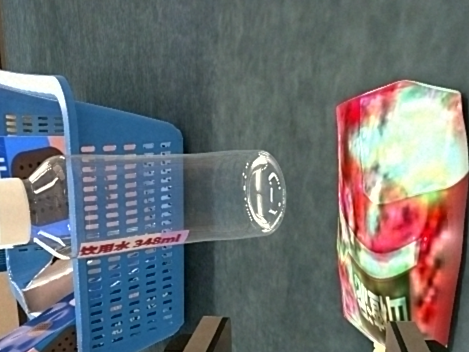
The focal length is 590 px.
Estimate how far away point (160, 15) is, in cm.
51.8
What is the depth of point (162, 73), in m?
0.531
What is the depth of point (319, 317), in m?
0.374
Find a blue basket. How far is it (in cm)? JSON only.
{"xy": [131, 345], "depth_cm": 51.6}
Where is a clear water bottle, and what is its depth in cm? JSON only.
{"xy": [166, 193], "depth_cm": 33.9}
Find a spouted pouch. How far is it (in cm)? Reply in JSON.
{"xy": [381, 219], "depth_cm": 28.2}
